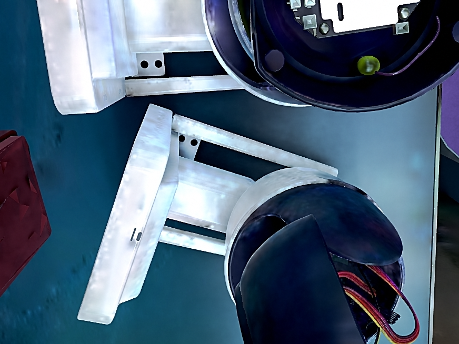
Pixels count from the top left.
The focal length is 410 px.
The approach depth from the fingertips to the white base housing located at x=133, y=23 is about 22 cm.
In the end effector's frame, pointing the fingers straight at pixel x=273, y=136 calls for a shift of 1 cm right and 9 cm down.
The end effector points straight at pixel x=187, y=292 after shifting 7 cm left and 24 cm down.
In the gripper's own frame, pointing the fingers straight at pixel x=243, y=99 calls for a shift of 1 cm left and 6 cm down.
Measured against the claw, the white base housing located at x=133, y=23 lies left.
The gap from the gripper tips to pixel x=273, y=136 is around 28 cm.
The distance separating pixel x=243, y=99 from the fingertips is 28 cm.
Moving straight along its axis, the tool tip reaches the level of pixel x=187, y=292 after 24 cm.
